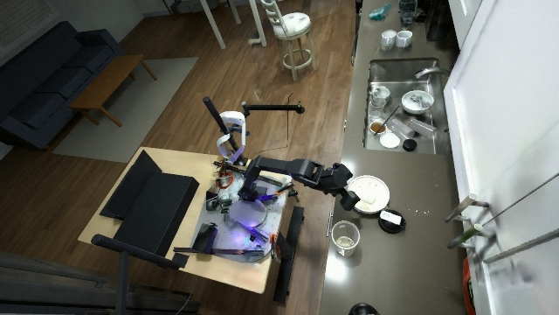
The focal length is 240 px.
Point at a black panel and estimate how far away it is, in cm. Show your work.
Position in the image: (138, 175)
Edges: (111, 217), (152, 160)
Size in pixels = sqrt((152 - 111)^2 + (217 - 160)^2) = 70 px
Physical size ≈ 42.1 cm
Depth = focal length * physical size / size in pixels = 240 * 42.1 / 70 = 144.3 cm
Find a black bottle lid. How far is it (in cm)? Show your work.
Position in the image: (390, 217)
Edges: (383, 230), (399, 213)
Size in pixels = sqrt((399 - 383)^2 + (230 - 213)^2) = 23 px
Physical size ≈ 9.5 cm
Depth = focal length * physical size / size in pixels = 240 * 9.5 / 23 = 99.1 cm
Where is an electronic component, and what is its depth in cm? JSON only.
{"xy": [217, 206], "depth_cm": 128.7}
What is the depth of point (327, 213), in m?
1.989
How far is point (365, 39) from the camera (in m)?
1.678
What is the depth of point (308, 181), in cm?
74.7
